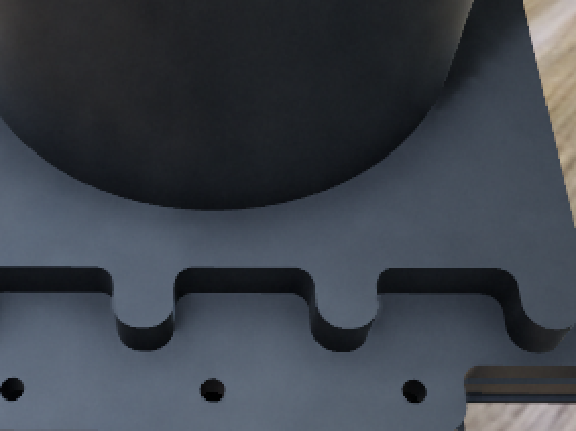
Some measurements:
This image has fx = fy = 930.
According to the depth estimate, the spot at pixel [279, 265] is 3.7 inches from the camera.
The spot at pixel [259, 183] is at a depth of 3.7 inches.
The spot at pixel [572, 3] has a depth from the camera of 18.4 inches.
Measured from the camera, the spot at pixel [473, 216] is 3.9 inches away.
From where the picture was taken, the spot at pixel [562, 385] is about 3.9 inches away.
